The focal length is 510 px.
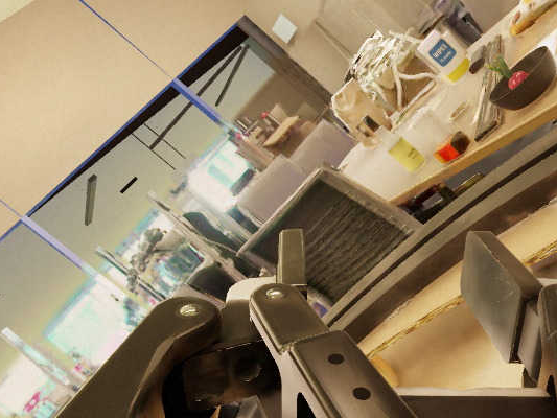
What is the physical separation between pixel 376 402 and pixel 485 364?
347 mm

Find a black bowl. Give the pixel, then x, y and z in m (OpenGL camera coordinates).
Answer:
(542,76), at (0.595, 0.297, -1.143)

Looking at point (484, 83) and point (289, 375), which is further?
point (484, 83)

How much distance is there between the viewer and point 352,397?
3.01 inches

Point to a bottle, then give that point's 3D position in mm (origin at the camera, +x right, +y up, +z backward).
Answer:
(388,140), at (349, 217, -1624)

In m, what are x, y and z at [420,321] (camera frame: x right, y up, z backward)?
(0.110, -0.087, -0.394)

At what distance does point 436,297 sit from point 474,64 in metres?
1.70

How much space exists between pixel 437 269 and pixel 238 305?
1.062 feet

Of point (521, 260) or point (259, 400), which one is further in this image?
point (521, 260)

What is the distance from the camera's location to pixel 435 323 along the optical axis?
1.592 feet

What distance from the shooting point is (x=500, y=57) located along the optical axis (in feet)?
4.07

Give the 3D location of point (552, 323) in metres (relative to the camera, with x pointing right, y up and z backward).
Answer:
(0.054, -0.023, -0.101)

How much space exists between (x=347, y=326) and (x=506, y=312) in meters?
0.33

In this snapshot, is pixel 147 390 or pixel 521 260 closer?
pixel 147 390

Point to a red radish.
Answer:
(500, 63)

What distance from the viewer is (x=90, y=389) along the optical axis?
84 millimetres

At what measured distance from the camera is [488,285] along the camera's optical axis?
0.14 m

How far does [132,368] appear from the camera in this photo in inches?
3.50

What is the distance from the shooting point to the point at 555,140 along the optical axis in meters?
0.36

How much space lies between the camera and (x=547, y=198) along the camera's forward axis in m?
0.35
